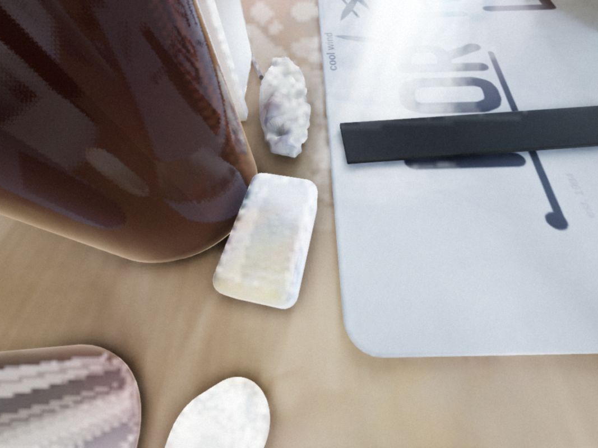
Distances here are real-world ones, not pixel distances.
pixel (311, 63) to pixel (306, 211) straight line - 133 millimetres
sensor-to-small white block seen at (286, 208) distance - 72 millimetres
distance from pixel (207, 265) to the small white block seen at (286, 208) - 43 millimetres
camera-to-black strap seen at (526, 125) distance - 102 millimetres
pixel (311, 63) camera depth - 147 millimetres
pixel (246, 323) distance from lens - 77 millimetres
